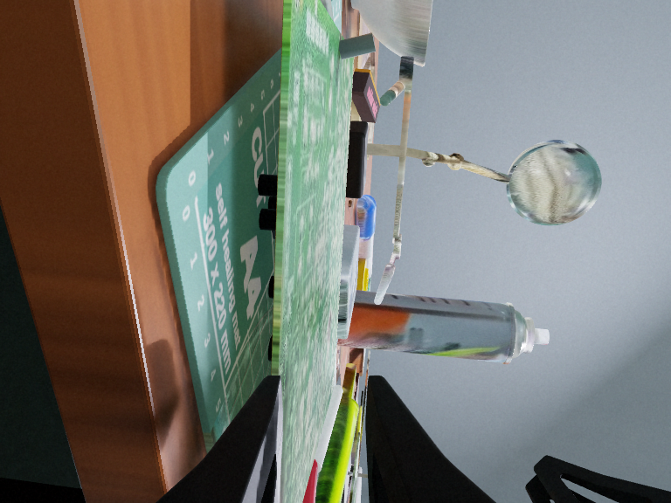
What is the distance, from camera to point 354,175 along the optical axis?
0.34 m

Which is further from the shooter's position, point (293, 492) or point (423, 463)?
point (293, 492)

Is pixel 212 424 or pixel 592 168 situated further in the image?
pixel 592 168

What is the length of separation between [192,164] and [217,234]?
20 mm

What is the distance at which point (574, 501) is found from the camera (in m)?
0.31

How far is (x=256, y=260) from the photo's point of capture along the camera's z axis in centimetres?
14.1

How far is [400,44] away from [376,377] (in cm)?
25.4

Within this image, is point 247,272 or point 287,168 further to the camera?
point 247,272

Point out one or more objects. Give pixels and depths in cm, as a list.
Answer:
- circuit board [324, 162]: 16.0 cm
- spray can [460, 319]: 39.6 cm

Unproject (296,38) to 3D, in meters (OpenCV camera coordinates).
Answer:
(-0.008, -0.043, 0.106)

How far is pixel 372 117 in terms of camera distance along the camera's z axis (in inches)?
14.65

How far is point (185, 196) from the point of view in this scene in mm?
90

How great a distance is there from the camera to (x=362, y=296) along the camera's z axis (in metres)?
0.41

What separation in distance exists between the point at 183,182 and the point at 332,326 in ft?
0.47

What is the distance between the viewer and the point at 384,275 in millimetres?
349

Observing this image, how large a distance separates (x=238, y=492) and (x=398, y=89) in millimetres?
271

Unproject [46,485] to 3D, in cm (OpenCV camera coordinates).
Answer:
(-59.5, 48.4, 108.5)

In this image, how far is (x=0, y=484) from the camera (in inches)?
42.77
